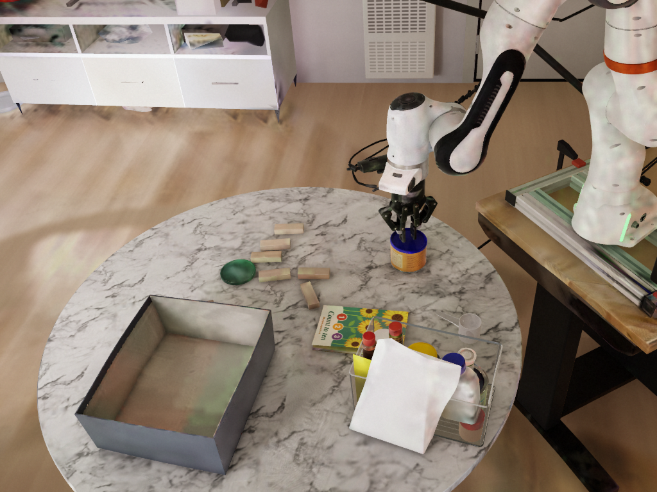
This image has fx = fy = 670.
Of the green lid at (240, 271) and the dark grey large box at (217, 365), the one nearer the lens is the dark grey large box.
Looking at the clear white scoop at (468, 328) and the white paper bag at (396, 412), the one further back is the clear white scoop.
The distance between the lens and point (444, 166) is 1.29 m.
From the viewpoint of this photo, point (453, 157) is 1.27 m away.
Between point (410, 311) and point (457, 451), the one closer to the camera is point (457, 451).
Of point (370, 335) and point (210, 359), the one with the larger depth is point (210, 359).
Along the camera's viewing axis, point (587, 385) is 2.07 m out.
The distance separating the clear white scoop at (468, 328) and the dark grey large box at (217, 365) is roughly 0.54 m.
